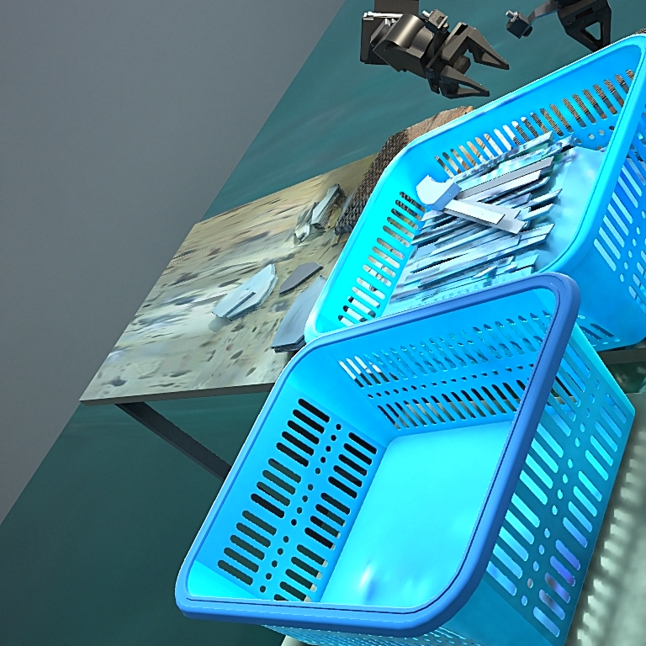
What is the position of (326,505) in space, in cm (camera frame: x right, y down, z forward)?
(0.5, 24.0, 137.2)

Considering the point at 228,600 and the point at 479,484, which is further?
the point at 479,484

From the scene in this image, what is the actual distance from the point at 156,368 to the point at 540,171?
128.7cm

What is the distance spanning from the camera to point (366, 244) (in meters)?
1.554

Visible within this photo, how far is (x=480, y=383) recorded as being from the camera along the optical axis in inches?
49.20

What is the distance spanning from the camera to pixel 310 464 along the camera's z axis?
1378 millimetres

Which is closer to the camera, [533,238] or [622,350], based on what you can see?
[622,350]

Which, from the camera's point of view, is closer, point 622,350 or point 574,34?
point 622,350

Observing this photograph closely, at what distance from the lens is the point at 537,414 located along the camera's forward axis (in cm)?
95.4

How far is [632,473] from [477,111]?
25.08 inches

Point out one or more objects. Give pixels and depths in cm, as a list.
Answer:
- blue plastic basket (404, 176): 162.0 cm
- flat bar (481, 215): 138.1 cm
- long flat grey strip (485, 187): 146.4 cm

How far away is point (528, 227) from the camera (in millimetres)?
1348

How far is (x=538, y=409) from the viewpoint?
956 mm

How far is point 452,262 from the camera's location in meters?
1.428

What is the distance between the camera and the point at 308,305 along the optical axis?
1.877m

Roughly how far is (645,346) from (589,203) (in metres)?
0.190

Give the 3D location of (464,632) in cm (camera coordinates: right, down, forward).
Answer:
(12.7, 27.7, 93.5)

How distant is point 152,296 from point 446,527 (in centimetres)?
174.1
